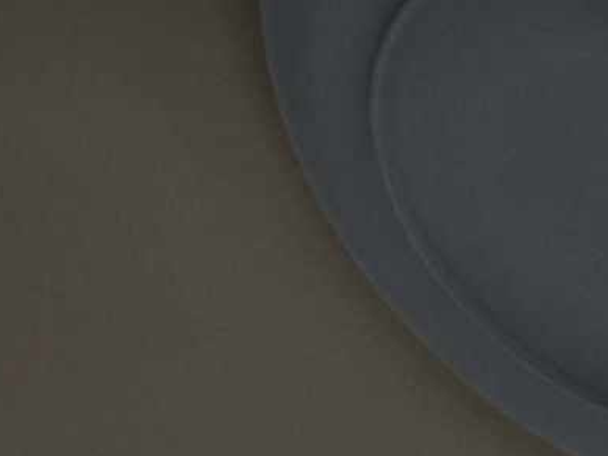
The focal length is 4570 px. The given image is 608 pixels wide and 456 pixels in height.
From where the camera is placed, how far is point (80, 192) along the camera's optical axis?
3.236 feet

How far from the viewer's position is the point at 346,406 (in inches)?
38.31

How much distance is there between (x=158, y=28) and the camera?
3.259 feet

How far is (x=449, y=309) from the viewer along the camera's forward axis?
92.8cm

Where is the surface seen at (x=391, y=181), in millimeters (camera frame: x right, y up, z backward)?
(17, 9, -910)

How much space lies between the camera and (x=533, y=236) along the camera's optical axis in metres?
0.901

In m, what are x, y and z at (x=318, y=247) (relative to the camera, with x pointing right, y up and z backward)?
(0.003, -0.004, -0.981)

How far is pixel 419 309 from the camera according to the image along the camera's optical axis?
0.935m

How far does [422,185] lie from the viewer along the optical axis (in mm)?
909

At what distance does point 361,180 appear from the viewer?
3.016 feet

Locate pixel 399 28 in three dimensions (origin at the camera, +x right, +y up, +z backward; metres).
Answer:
(0.018, 0.038, -0.882)

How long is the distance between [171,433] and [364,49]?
0.388 feet

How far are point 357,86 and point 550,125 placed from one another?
0.145ft

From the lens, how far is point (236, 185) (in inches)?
38.77
